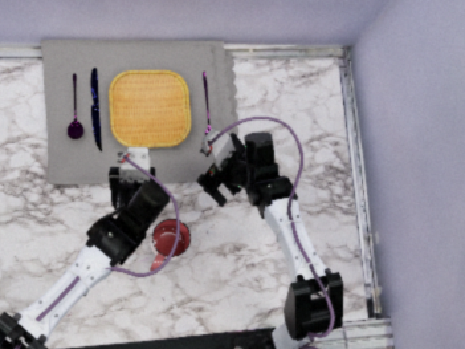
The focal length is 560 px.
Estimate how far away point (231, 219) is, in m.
1.42
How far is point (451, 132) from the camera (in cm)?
113.7
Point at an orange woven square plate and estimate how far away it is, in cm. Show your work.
Position in the image: (166, 122)
Endpoints: (108, 108), (190, 108)
Span in the image = 190 - 108 = 82 px
True span ≈ 20.2 cm
Depth = focal length * true span / span in the image = 560 * 20.2 / 82 = 138.0 cm
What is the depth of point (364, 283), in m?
1.47
